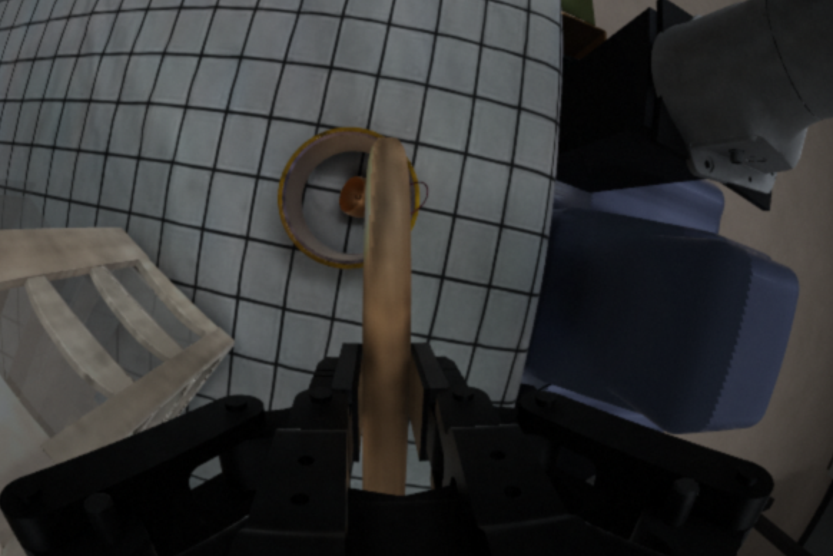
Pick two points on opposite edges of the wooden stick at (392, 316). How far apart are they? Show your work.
True size ~ 1.4 cm
Edge pixels: (362, 316), (410, 316)
Apparent size = 410 - 362 = 48 px
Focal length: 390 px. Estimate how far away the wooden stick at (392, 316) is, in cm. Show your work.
Depth = focal length * true size / apparent size = 390 * 1.4 / 48 = 11.4 cm
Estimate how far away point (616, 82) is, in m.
0.344
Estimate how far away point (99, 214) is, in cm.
29.6
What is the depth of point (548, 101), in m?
0.286
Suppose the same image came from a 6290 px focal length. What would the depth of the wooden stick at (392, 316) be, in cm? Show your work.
Depth = focal length * true size / apparent size = 6290 * 1.4 / 48 = 183.5 cm
